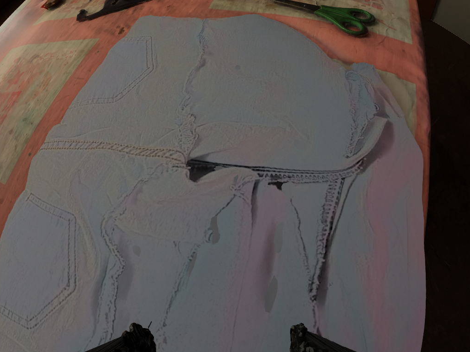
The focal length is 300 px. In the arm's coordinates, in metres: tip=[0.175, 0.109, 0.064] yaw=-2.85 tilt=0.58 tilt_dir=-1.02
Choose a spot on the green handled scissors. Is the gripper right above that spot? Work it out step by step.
Green handled scissors: pixel (339, 13)
Going straight down, the gripper lands at: (251, 331)
Error right in the image: about 0.119 m
Error up in the image: about 0.319 m
Image right, in the arm's axes = (cos(yaw), sin(yaw)) = (cos(-2.85), sin(-2.85)) = (-0.958, -0.287)
Image up, in the arm's axes = (-sin(yaw), cos(yaw)) = (0.287, -0.958)
Move = error right * image right + error up * image up = 0.119 * (-0.958, -0.287) + 0.319 * (0.287, -0.958) = (-0.022, -0.340) m
New position = tip + move = (0.175, 0.109) + (-0.022, -0.340) = (0.153, -0.231) m
Distance to move = sqrt((-0.022)^2 + (-0.340)^2) = 0.341 m
Lined up (within 0.02 m)? 0.341 >= 0.02, so no
